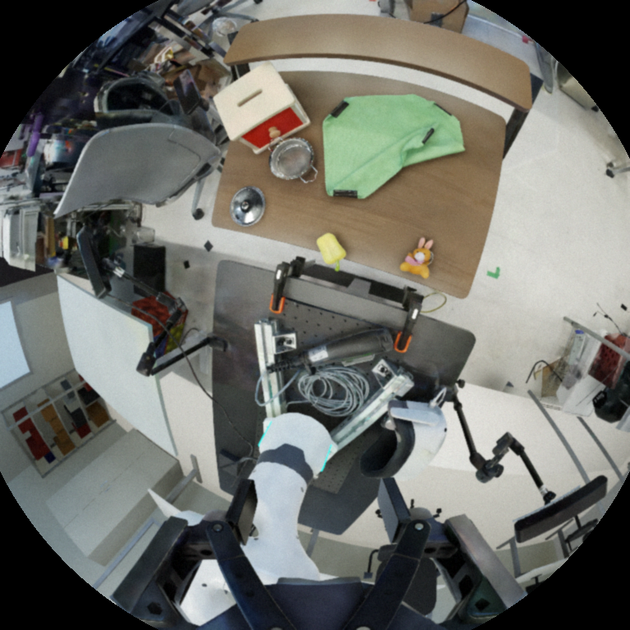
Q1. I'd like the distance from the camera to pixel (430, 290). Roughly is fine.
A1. 44 inches

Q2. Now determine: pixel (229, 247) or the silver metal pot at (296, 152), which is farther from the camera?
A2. pixel (229, 247)

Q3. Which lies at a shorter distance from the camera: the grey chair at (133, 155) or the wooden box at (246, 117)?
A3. the wooden box

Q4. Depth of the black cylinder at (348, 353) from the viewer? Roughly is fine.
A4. 17 inches

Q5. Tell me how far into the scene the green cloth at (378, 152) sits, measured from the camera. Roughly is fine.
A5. 16 inches

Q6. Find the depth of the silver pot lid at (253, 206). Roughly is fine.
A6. 20 inches

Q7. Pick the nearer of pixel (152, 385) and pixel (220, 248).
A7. pixel (152, 385)

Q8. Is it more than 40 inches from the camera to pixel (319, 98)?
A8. nope

